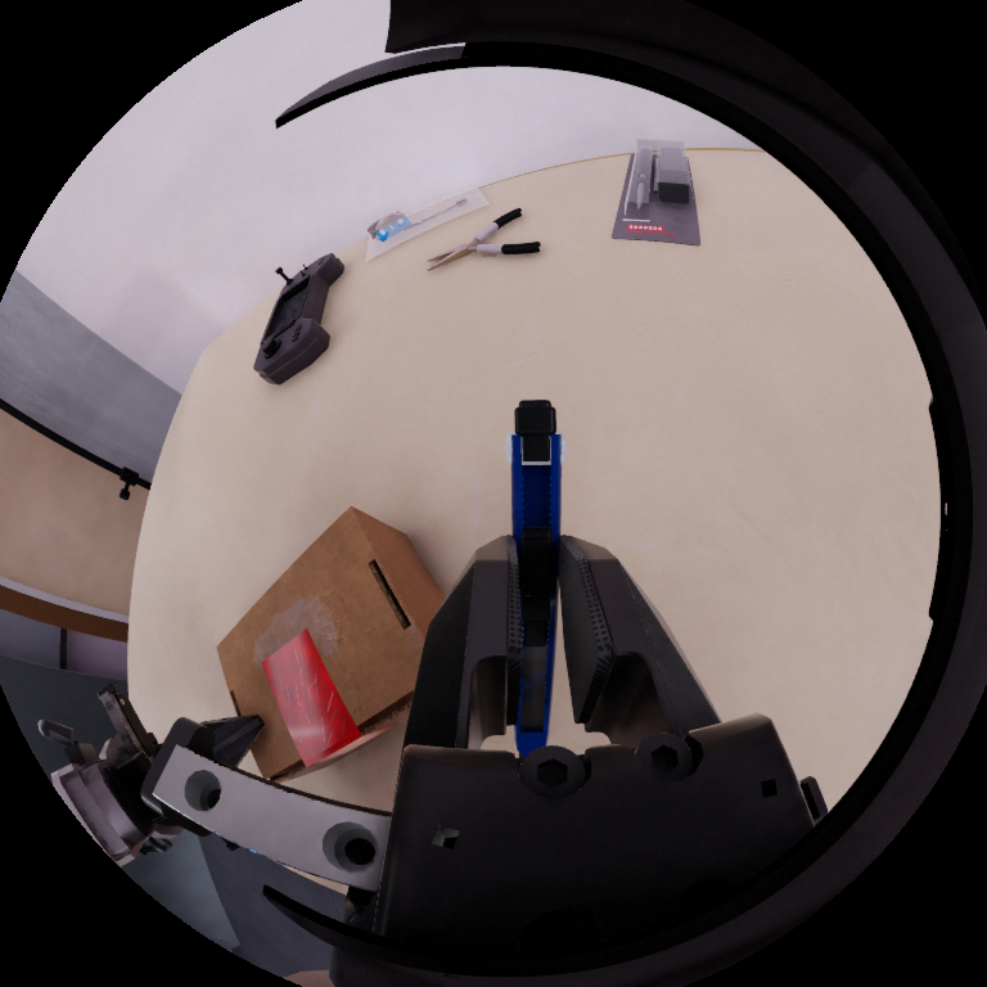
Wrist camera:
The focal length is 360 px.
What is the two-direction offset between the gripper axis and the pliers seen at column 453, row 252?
3 in left, 6 in up.
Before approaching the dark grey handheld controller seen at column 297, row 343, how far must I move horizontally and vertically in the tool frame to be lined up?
9 in left, 2 in up.
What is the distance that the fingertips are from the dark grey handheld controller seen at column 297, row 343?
14 in.
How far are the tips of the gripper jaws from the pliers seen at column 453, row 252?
14 in.
